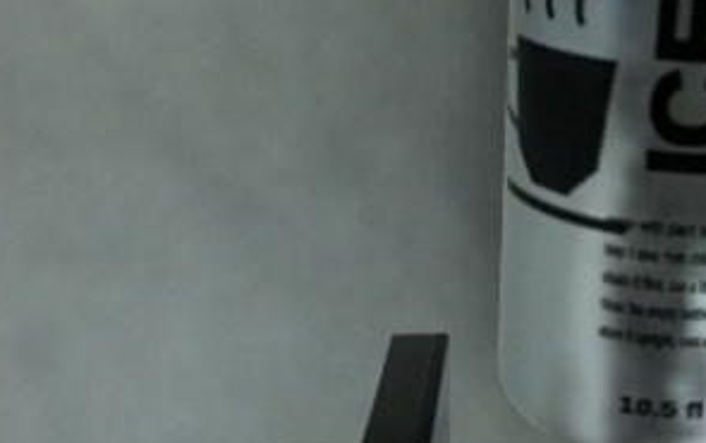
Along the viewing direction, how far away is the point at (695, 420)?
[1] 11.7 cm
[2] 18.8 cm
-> 2
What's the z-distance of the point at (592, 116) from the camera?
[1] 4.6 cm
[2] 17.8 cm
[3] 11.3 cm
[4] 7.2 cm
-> 2
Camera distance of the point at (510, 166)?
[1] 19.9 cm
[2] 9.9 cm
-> 1
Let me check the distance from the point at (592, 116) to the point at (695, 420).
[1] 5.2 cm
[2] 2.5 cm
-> 1
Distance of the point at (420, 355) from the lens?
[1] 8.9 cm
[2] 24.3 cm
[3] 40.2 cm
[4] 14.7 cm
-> 4
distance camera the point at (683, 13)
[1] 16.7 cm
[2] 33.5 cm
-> 1
